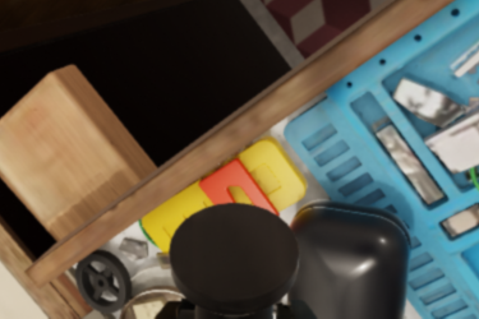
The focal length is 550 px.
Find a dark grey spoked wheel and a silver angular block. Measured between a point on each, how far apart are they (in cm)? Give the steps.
Dark grey spoked wheel: at (83, 283), depth ~ 29.8 cm
Silver angular block: at (433, 101), depth ~ 21.8 cm
Offset across the image ~ 18.6 cm
Depth offset = 29.8 - 21.8 = 8.0 cm
Straight-line distance = sqrt(offset across the image**2 + depth offset**2) = sqrt(18.6**2 + 8.0**2) = 20.2 cm
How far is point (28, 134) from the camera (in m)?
0.305
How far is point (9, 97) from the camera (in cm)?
36.8
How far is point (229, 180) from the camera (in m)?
0.251
